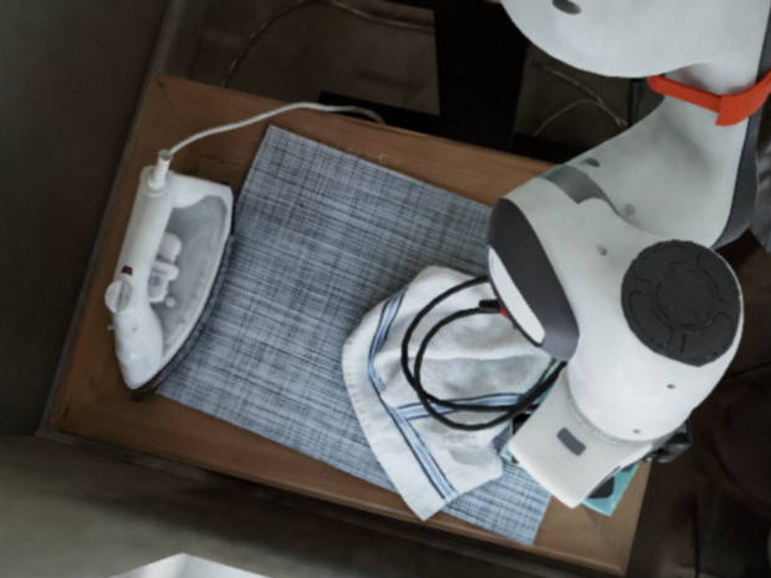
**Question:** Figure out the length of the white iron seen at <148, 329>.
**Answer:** Approx. 24.4 cm

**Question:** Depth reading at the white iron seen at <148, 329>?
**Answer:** Approx. 93.7 cm

